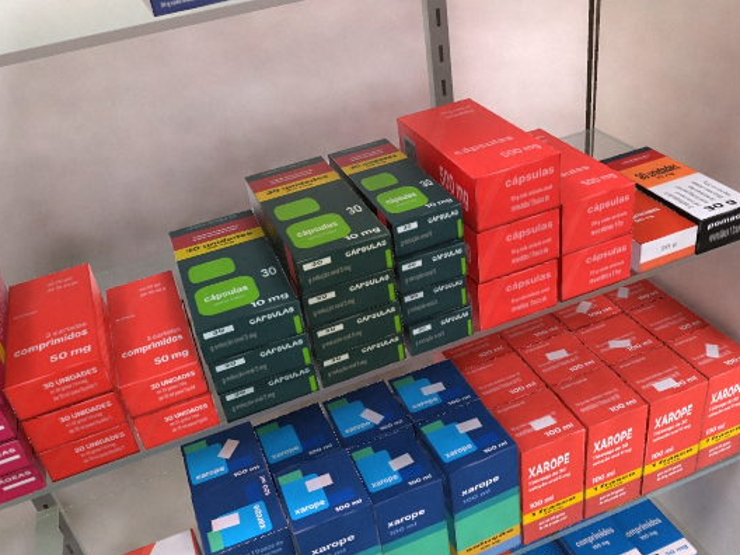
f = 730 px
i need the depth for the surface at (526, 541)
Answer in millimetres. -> The z-distance from the camera to the surface at (526, 541) is 653 millimetres.
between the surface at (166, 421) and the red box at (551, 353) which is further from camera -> Measured from the camera, the farther of the surface at (166, 421) and the red box at (551, 353) is the red box at (551, 353).
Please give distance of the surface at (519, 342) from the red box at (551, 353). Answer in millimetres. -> The actual distance between the surface at (519, 342) and the red box at (551, 353) is close to 34 millimetres.
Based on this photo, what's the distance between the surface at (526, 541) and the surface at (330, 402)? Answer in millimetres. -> The 3D distance between the surface at (526, 541) and the surface at (330, 402) comes to 213 millimetres.
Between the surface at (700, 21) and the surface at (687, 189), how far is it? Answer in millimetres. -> The vector from the surface at (687, 189) to the surface at (700, 21) has a length of 147 millimetres.
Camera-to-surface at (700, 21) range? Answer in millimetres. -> From where the picture was taken, the surface at (700, 21) is about 605 millimetres away.
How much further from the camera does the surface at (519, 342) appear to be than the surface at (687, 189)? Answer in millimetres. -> The distance from the camera to the surface at (519, 342) exceeds that to the surface at (687, 189) by 131 millimetres.
